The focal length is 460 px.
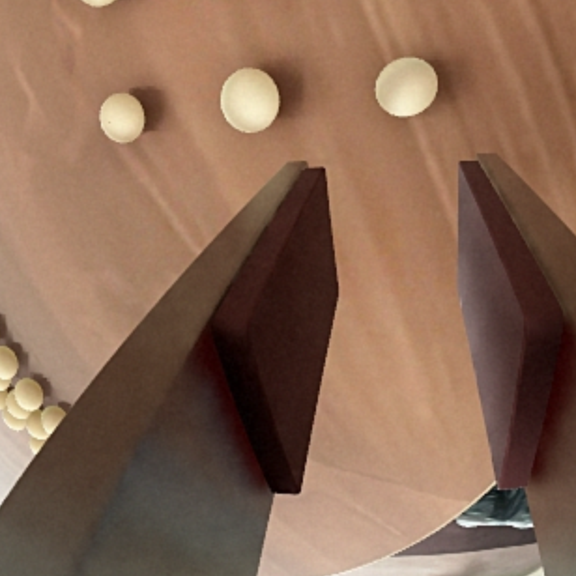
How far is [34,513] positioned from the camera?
0.067 feet

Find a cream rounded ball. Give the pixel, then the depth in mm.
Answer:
(122, 124), 100 mm

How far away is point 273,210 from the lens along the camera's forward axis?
0.05 meters

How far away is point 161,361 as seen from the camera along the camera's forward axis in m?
0.03

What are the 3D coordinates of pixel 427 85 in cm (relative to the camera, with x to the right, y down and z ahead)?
(2.7, -4.0, 8.1)

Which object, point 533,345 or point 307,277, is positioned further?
point 307,277

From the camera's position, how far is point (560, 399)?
0.098ft

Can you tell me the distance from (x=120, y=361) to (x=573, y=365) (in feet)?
0.10

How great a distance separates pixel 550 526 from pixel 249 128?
0.09 meters

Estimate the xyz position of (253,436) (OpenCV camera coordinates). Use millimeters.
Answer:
(-4, 14, 41)

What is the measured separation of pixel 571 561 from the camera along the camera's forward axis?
0.03 meters

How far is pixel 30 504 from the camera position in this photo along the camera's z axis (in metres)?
0.02

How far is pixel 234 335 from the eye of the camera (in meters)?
0.04

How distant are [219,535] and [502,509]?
52.4 cm

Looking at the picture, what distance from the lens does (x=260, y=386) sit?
0.123ft

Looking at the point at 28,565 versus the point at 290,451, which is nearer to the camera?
the point at 28,565

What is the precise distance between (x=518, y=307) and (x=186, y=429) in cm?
2.6
